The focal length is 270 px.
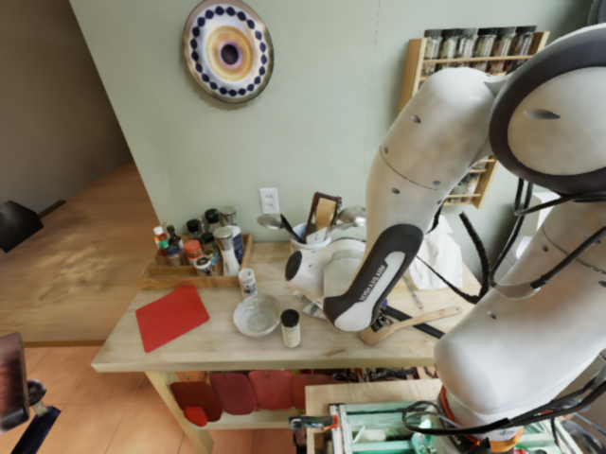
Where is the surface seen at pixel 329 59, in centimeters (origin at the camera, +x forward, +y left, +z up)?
(79.0, -7.8, 50.1)

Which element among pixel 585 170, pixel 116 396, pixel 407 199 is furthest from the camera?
pixel 116 396

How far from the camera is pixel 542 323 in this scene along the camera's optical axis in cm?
28.6

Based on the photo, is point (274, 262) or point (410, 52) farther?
point (274, 262)

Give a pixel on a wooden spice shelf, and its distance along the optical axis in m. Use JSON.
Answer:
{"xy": [413, 68], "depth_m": 0.738}

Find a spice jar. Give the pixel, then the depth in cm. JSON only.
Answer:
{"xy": [486, 37], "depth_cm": 69.6}

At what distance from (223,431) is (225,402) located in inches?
25.49

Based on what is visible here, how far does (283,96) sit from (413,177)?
2.206 feet

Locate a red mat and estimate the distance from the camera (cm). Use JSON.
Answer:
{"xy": [187, 307], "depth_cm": 87.1}

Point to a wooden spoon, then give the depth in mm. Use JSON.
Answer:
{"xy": [371, 337], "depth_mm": 752}

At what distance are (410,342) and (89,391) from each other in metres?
1.847

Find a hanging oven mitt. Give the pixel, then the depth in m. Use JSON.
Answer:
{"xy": [267, 392], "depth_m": 0.885}

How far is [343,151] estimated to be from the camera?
0.946 metres

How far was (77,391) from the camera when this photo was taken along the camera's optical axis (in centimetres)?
154.4

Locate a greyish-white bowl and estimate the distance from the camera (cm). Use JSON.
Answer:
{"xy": [246, 319], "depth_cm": 81.5}

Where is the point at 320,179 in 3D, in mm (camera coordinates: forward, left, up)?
(1005, -66, 181)

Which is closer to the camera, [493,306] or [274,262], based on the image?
[493,306]

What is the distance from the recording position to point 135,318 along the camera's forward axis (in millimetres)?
847

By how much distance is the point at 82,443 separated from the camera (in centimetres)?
133.4

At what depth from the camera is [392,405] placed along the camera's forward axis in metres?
0.629

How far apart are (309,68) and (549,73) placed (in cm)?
75.3

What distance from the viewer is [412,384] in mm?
702

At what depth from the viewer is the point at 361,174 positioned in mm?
995
